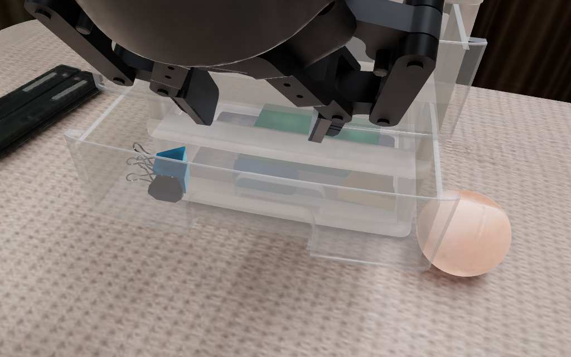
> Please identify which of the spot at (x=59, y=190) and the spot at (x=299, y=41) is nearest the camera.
From the camera's viewpoint, the closer of the spot at (x=59, y=190) and the spot at (x=299, y=41) is the spot at (x=299, y=41).
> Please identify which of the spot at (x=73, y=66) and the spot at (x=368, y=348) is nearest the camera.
From the camera's viewpoint, the closer of the spot at (x=73, y=66) and the spot at (x=368, y=348) is the spot at (x=368, y=348).
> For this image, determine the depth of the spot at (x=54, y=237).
The camera is separated from the spot at (x=54, y=237) by 348 millimetres.
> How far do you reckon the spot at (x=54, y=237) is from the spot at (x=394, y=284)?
Taking depth into account, the spot at (x=54, y=237) and the spot at (x=394, y=284) are 256 millimetres apart.
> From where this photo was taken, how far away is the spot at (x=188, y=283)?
The camera sees the spot at (x=188, y=283) at a depth of 322 millimetres.
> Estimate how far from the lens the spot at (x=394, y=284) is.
Along the camera's viewing axis, the spot at (x=394, y=284) is 328 millimetres out.
